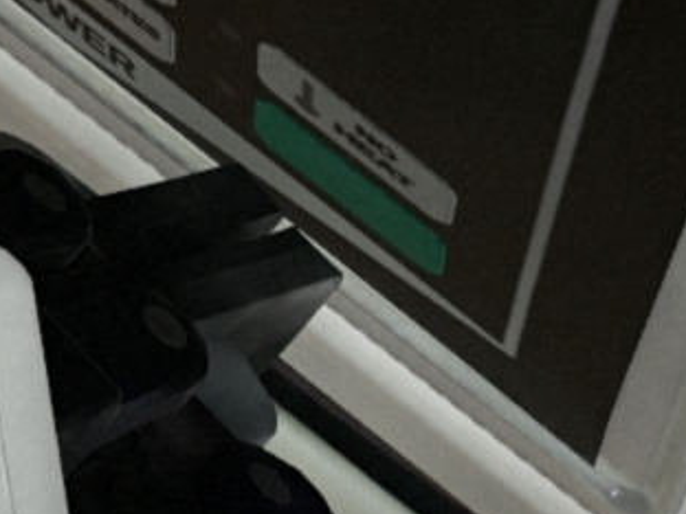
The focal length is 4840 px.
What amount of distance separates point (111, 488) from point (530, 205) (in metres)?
0.051

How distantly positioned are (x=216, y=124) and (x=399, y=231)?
0.026 m

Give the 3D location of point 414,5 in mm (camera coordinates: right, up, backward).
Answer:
(6, 23, -440)

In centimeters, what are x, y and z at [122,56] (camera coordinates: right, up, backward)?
(-2.3, 2.1, -51.1)

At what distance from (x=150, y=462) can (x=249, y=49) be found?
65 millimetres

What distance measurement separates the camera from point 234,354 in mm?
455

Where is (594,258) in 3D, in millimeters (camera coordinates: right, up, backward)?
(24, 0, -460)

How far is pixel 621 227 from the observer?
448mm

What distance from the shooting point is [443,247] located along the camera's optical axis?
488 millimetres

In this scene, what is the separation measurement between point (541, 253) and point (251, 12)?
37 millimetres

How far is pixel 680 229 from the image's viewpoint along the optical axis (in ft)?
1.438

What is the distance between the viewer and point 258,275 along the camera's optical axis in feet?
1.519

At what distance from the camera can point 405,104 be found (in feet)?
1.517

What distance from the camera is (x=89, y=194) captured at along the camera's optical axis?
45.9 centimetres

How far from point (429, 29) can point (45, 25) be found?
0.088 metres

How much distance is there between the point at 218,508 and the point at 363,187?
0.074 m

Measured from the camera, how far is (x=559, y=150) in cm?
44.4

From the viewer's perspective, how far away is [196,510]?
0.428m
